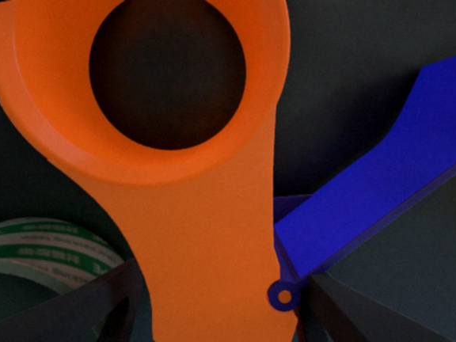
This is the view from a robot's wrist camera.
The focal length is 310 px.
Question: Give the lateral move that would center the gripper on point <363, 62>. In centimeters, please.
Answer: Right by 6.6 cm

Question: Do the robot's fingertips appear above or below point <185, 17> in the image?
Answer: Below

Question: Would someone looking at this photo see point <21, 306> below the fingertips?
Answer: Yes

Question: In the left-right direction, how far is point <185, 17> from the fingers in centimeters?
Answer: Left by 1.3 cm

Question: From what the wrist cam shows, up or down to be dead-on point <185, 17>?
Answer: Up

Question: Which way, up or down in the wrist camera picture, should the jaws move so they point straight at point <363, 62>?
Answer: Up

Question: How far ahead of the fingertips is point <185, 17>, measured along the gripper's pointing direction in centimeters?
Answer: About 4.2 cm

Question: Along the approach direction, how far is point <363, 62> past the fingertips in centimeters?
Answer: About 4.7 cm

